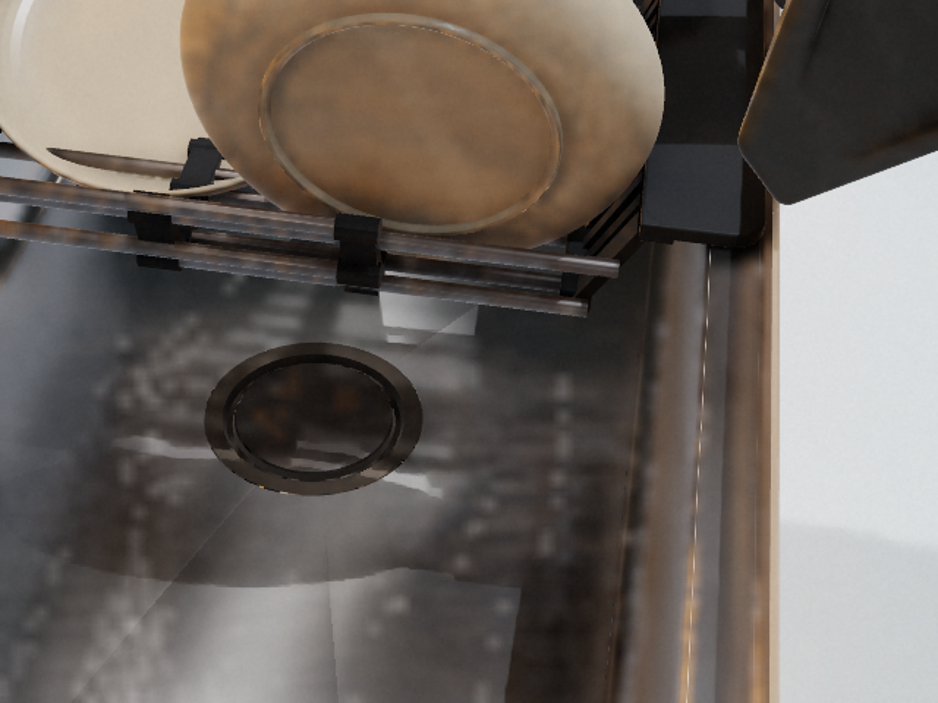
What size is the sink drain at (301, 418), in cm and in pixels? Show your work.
True size ≈ 8.1 cm
Edges: (234, 418), (392, 418)
Size in the image = 392 - 234 = 158 px
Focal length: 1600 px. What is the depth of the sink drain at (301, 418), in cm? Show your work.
Distance from the camera = focal length · true size / size in the image = 1600 · 8.1 / 158 = 82.0 cm
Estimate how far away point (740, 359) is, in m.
0.584
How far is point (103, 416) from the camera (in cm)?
81.4
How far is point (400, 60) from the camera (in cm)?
59.3
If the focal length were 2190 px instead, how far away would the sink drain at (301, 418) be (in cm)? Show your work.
Distance from the camera = focal length · true size / size in the image = 2190 · 8.1 / 158 = 112.3 cm
